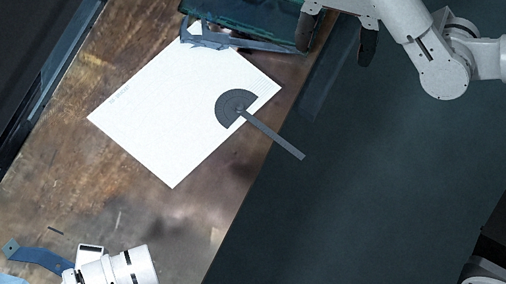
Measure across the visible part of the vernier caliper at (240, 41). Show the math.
Real size ≈ 23.1 cm
Edges: (180, 29), (299, 54)
Size in pixels = √((299 - 180)² + (54 - 29)²) = 122 px
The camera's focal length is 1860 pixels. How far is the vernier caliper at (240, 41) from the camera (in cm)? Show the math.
Depth = focal length × real size / size in pixels = 1860 × 23.1 / 122 = 352.2 cm
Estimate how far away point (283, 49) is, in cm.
350.7
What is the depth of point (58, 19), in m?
1.55
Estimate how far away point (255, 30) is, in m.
3.53
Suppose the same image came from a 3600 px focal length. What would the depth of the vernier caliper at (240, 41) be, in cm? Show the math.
Depth = focal length × real size / size in pixels = 3600 × 23.1 / 122 = 681.6 cm
